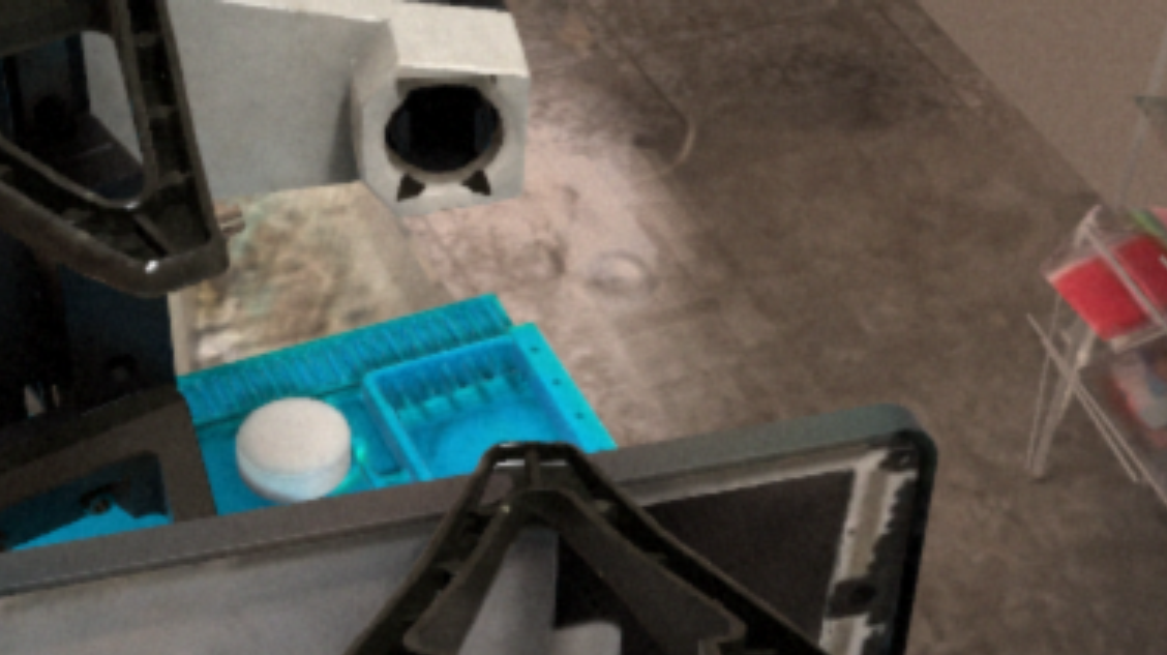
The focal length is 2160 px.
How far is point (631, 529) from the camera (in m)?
0.29
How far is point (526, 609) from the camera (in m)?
0.32
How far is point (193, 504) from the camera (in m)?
0.39
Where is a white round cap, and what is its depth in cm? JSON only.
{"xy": [290, 448], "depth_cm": 61.1}
